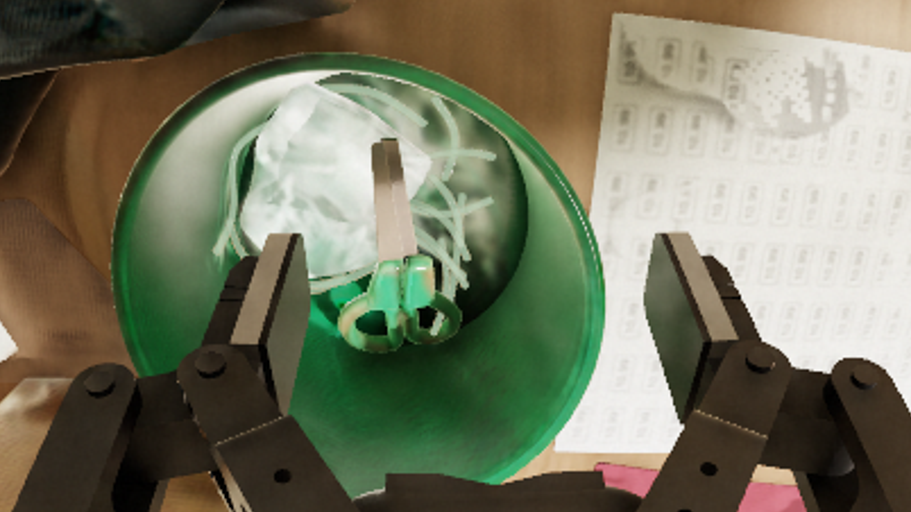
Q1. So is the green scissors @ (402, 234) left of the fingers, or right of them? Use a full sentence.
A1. To center on the green scissors @ (402, 234), the arm must translate left.

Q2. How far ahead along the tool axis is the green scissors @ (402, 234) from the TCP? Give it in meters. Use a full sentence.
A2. The approach depth from the fingertips to the green scissors @ (402, 234) is about 0.099 metres.

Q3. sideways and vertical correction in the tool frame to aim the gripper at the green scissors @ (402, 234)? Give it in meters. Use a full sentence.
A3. The alignment correction needed for the green scissors @ (402, 234) in the gripper's own frame is 0.024 metres to the left and 0.061 metres down.

